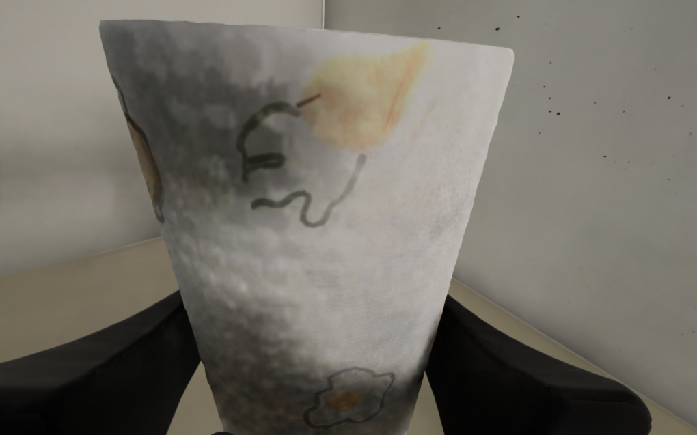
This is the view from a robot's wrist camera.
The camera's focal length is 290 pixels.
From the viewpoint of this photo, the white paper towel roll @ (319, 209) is 4.2 centimetres away.
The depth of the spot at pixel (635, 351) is 37.5 centimetres.
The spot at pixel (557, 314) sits 43.7 centimetres from the camera.
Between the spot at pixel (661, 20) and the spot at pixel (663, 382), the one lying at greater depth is the spot at pixel (663, 382).
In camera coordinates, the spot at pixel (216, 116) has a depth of 3.7 centimetres.
